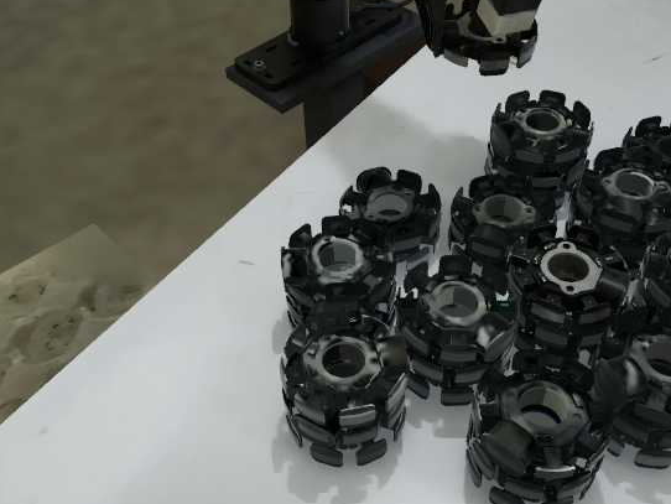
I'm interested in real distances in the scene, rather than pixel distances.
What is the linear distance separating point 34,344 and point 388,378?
2.773 ft

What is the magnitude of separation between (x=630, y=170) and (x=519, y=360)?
213mm

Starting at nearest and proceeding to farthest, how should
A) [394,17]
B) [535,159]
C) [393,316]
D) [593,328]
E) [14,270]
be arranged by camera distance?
[593,328] → [393,316] → [535,159] → [394,17] → [14,270]

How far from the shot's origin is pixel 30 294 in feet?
4.195

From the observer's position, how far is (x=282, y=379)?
0.524 metres

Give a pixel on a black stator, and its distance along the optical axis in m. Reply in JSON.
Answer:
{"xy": [341, 238], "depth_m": 0.611}

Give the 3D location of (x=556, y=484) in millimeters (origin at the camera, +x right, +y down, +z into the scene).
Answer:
(143, 150, 521)

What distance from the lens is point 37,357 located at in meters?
1.190

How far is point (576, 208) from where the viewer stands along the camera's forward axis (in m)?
0.659

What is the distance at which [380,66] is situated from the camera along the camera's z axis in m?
1.471

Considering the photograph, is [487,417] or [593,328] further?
[593,328]

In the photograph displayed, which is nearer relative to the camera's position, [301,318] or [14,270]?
[301,318]

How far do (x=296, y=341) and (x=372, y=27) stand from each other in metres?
0.475

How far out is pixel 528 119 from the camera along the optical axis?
0.708 metres

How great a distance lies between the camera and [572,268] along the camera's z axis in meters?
0.597

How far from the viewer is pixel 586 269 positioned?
23.01 inches

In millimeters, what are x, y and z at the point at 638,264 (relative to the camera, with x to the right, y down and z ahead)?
(239, 10, 642)

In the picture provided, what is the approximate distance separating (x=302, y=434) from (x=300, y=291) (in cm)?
10.1
